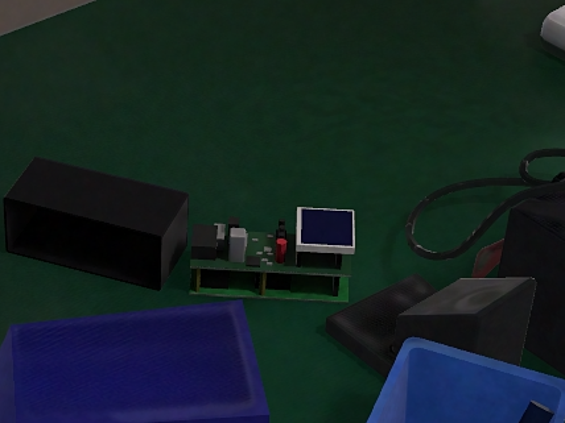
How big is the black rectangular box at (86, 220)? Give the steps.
Physical size ≈ 10.9 cm
Edges: (2, 199), (187, 245)
Apparent size = sqrt((187 - 2)^2 + (245 - 199)^2) = 191 px
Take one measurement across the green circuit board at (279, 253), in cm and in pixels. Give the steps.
Physical size ≈ 9.0 cm
Edges: (191, 248), (350, 257)
Apparent size = sqrt((350 - 191)^2 + (257 - 248)^2) = 159 px
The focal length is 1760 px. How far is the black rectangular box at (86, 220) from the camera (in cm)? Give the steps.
Depth = focal length * physical size / apparent size = 1760 * 10.9 / 191 = 100.4 cm
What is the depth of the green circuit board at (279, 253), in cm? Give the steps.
Depth = focal length * physical size / apparent size = 1760 * 9.0 / 159 = 99.6 cm
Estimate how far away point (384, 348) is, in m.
0.947
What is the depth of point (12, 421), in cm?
83.2
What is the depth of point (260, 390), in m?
0.847
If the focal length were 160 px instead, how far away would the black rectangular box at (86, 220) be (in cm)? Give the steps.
Depth = focal length * physical size / apparent size = 160 * 10.9 / 191 = 9.1 cm
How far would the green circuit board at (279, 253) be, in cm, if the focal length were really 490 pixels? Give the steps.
Depth = focal length * physical size / apparent size = 490 * 9.0 / 159 = 27.7 cm
